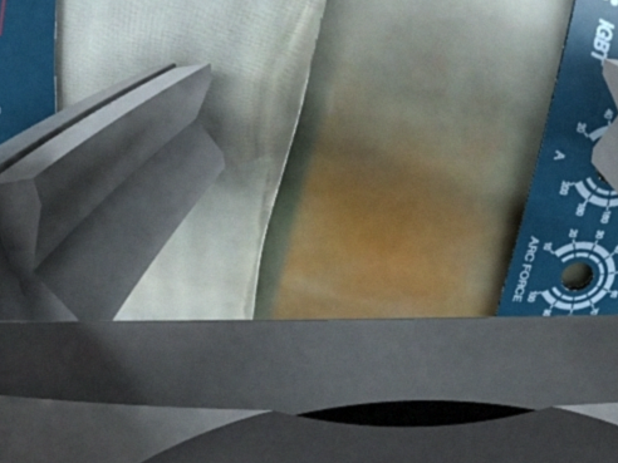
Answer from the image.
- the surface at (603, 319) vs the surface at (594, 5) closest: The surface at (603, 319).
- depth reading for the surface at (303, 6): 4 inches.
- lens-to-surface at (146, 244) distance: 3 inches.
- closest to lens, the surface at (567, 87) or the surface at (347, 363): The surface at (347, 363).
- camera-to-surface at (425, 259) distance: 5 inches.
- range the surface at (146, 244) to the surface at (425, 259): 3 inches.
